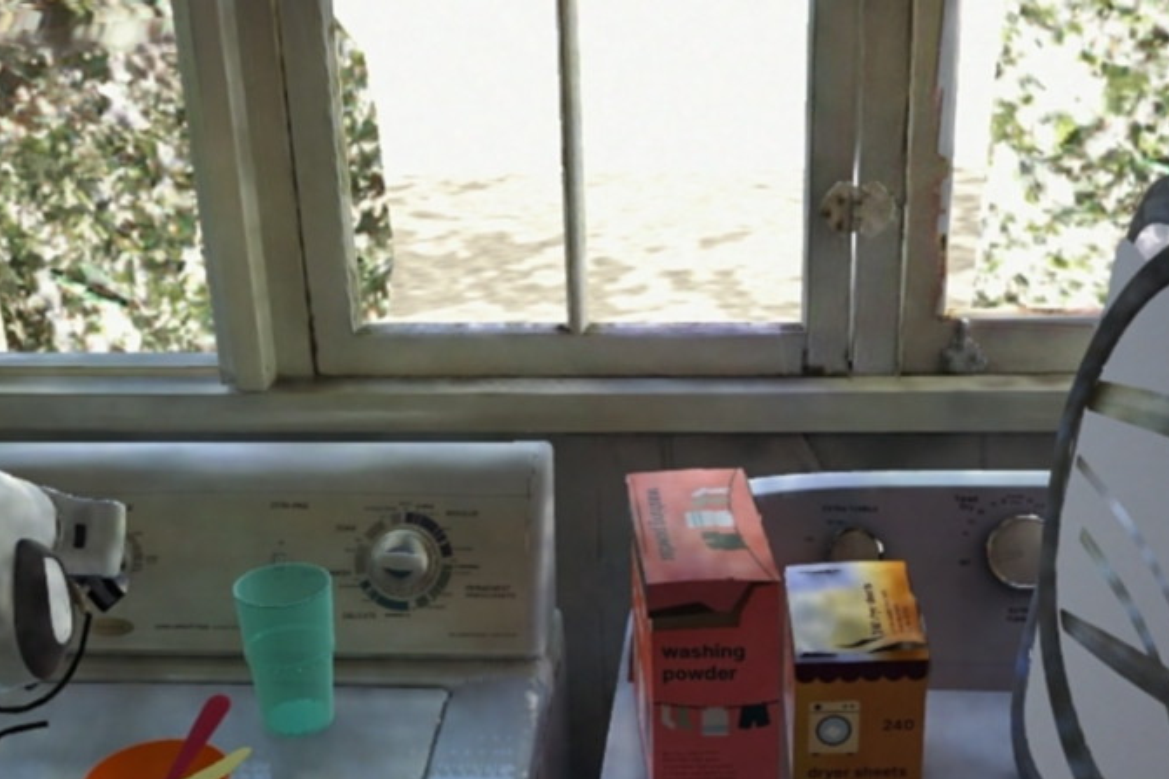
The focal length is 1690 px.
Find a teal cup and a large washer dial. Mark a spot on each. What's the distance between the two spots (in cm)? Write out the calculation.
Teal cup: at (298, 666), depth: about 148.1 cm
Large washer dial: at (391, 549), depth: about 159.8 cm
Offset in the image plane: about 12.1 cm
Depth offset = 159.8 - 148.1 = 11.7 cm
Distance = sqrt(offset in the image plane^2 + depth offset^2) = sqrt(12.1^2 + 11.7^2) = 16.8 cm
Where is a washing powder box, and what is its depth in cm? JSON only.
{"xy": [734, 605], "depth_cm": 128.0}
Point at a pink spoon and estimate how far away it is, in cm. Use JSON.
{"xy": [218, 706], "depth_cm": 144.1}
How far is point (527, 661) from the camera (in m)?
1.607
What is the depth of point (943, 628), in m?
1.548
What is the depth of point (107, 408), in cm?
186.6
